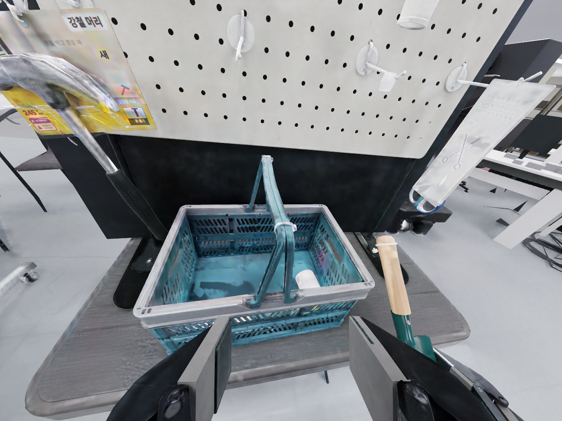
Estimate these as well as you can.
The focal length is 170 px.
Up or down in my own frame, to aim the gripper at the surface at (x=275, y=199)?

up

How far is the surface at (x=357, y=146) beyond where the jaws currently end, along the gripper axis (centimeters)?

roughly 24 cm

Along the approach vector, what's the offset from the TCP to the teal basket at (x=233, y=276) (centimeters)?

roughly 29 cm

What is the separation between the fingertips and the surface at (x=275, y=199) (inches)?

roughly 5 in

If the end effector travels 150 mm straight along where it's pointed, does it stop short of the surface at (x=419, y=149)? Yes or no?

yes

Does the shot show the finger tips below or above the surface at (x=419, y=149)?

below

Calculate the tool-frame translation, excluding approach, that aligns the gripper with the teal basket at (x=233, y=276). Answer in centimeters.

left by 11 cm and down by 7 cm

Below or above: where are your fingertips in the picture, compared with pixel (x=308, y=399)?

above

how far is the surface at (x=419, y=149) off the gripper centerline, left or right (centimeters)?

right by 29 cm

